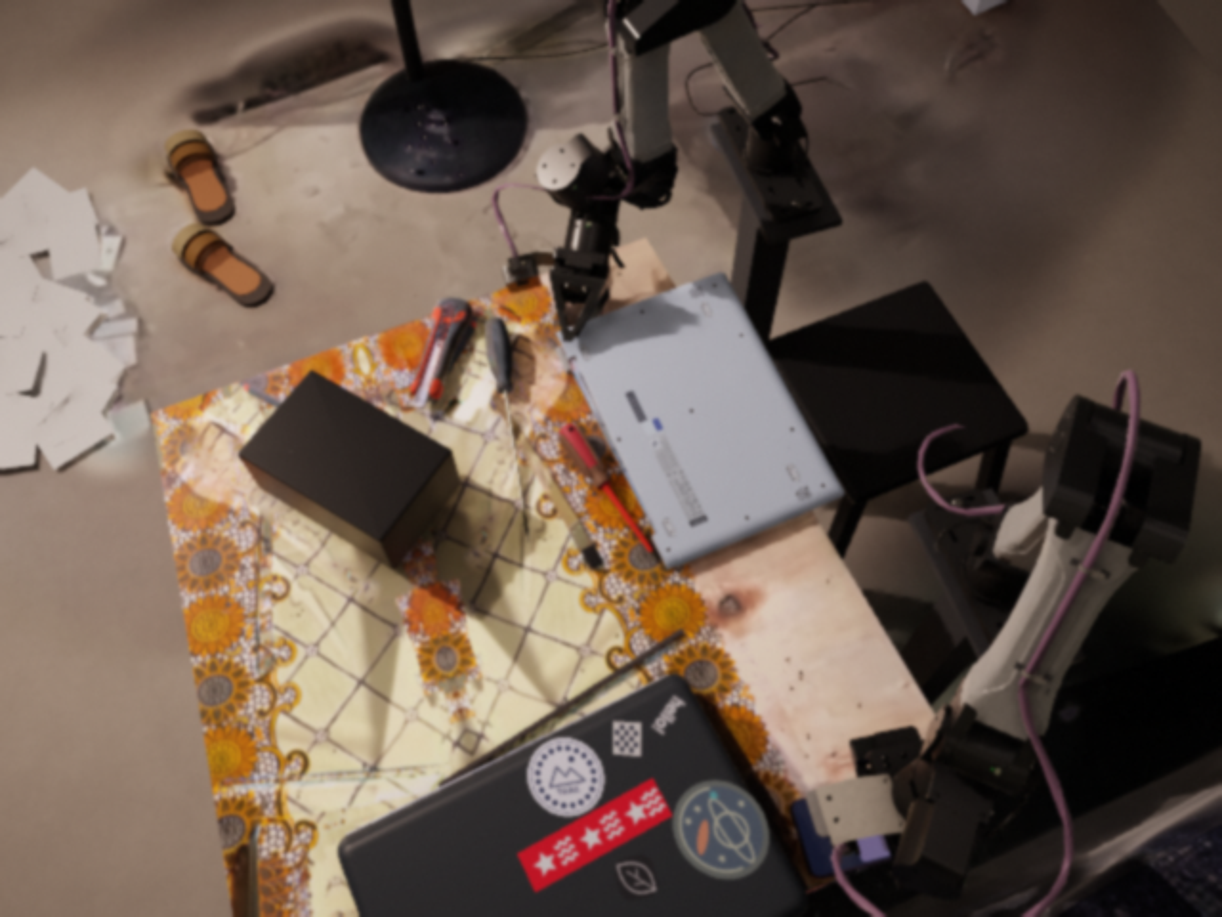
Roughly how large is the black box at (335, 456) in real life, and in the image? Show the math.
Physical size ≈ 21.4 cm
Endpoints: (270, 416), (435, 518)
Size in pixels = sqrt((435 - 270)^2 + (518 - 416)^2) = 194 px
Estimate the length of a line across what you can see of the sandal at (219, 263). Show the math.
Physical size ≈ 26.7 cm
Endpoints: (177, 234), (270, 297)
Size in pixels = sqrt((270 - 177)^2 + (297 - 234)^2) = 112 px
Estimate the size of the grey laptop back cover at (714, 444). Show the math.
Physical size ≈ 31.9 cm
Endpoints: (645, 298), (756, 532)
Size in pixels = sqrt((756 - 645)^2 + (532 - 298)^2) = 259 px
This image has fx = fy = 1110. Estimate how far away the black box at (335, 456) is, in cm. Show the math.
Distance from the camera = focal length * physical size / size in pixels = 1110 * 21.4 / 194 = 122.4 cm
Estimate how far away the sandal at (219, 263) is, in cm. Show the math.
Distance from the camera = focal length * physical size / size in pixels = 1110 * 26.7 / 112 = 264.6 cm
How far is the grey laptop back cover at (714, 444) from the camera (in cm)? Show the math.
Distance from the camera = focal length * physical size / size in pixels = 1110 * 31.9 / 259 = 136.7 cm
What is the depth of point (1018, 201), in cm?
263.0
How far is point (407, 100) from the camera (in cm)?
269.3
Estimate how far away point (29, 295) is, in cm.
249.9
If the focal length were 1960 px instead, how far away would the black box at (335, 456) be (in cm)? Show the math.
Distance from the camera = focal length * physical size / size in pixels = 1960 * 21.4 / 194 = 216.2 cm
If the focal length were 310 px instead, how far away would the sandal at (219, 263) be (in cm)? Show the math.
Distance from the camera = focal length * physical size / size in pixels = 310 * 26.7 / 112 = 73.9 cm
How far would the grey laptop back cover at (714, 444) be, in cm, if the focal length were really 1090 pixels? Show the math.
Distance from the camera = focal length * physical size / size in pixels = 1090 * 31.9 / 259 = 134.3 cm
